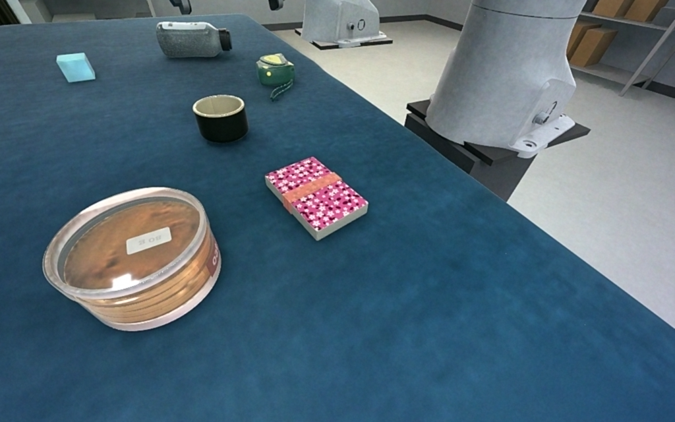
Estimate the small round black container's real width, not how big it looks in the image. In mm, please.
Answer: about 56 millimetres
